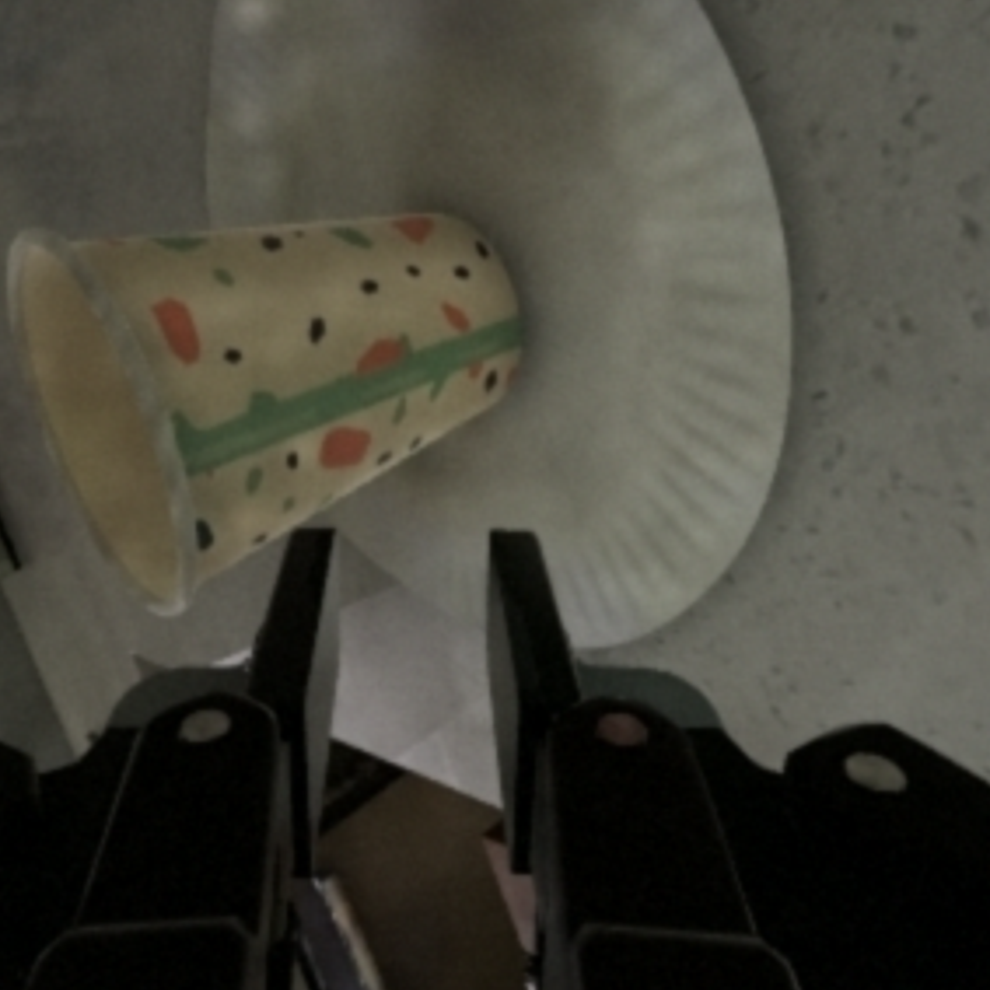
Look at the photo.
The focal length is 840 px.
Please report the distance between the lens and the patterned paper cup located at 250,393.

7 inches

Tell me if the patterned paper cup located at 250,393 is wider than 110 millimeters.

nope

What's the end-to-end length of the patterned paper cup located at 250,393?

5 inches

